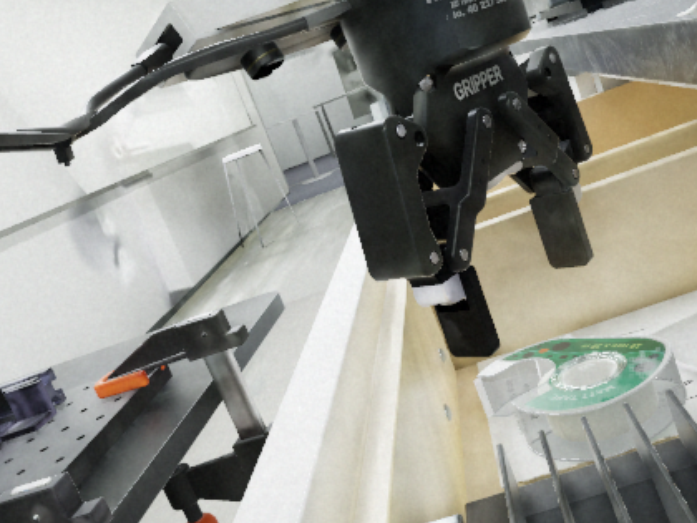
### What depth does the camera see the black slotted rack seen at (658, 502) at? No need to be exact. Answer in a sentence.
It's roughly 11 in from the lens.

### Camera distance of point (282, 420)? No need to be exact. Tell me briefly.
9 in.

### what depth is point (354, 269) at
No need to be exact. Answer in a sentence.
It's 15 in away.

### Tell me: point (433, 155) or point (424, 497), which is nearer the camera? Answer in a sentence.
Point (424, 497) is nearer.

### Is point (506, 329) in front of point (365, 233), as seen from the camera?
no

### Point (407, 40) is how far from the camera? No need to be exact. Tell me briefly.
12 in.

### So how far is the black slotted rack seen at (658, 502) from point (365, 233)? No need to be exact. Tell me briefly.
Approximately 6 in.

